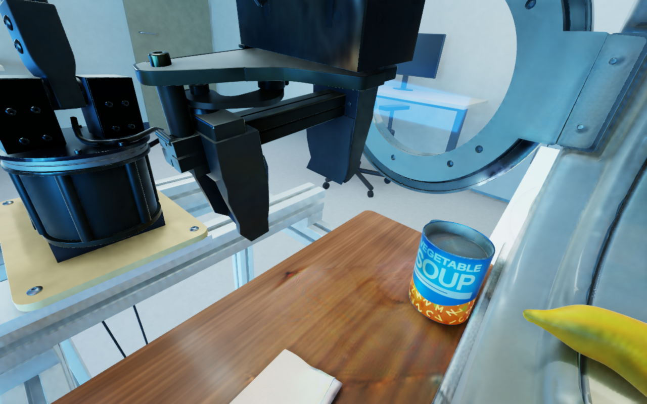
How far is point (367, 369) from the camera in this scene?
230mm

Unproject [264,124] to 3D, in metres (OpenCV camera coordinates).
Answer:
(-0.021, -0.027, 0.095)

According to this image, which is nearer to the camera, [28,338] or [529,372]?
[529,372]

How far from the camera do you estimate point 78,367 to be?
1.460 ft

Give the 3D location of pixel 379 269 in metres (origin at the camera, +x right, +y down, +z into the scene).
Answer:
(0.069, 0.084, 0.341)

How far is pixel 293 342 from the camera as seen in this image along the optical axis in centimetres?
24.6

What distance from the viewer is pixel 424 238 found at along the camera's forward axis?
26.6 centimetres

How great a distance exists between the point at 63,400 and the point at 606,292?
0.363 meters

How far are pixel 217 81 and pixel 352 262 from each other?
0.999 feet

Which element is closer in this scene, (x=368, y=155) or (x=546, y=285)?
(x=546, y=285)

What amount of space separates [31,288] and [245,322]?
0.527 feet

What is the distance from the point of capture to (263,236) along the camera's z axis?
0.371 meters

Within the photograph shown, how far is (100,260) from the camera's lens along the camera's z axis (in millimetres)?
236

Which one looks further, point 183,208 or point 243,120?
point 183,208

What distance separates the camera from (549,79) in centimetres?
21.0

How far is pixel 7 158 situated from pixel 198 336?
188 mm

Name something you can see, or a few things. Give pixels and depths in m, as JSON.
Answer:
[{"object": "yellow banana", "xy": [600, 325], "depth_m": 0.129}, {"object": "tin can", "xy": [455, 293], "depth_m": 0.258}]

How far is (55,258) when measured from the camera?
0.228 m
